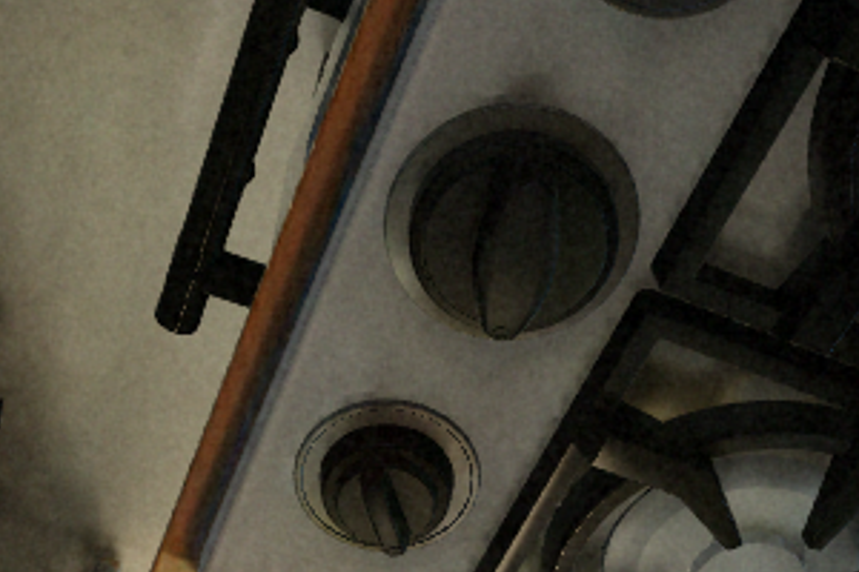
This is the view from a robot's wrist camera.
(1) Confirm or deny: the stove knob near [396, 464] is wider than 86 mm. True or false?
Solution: False.
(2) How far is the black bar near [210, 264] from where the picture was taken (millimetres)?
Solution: 382
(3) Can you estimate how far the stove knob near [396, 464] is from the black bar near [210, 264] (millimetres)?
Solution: 109
